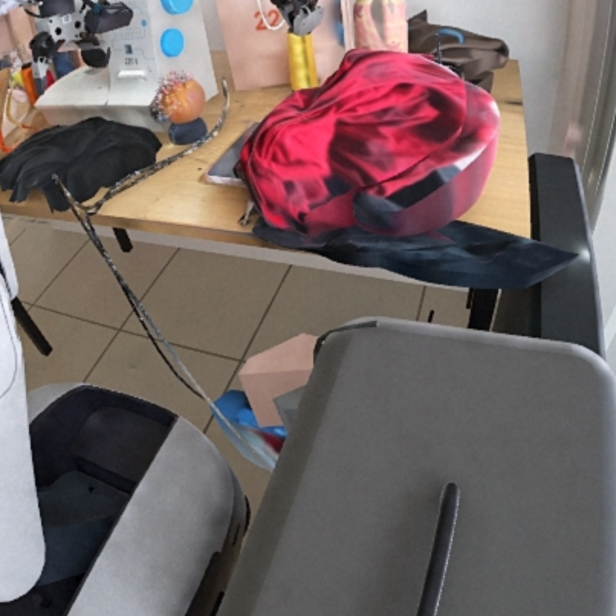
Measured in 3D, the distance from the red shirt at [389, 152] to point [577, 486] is 359 mm.
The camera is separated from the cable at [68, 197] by 597 mm.
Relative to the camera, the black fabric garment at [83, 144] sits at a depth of 743 mm.
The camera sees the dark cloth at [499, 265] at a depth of 466 mm.
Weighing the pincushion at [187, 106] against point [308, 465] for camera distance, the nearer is point [308, 465].
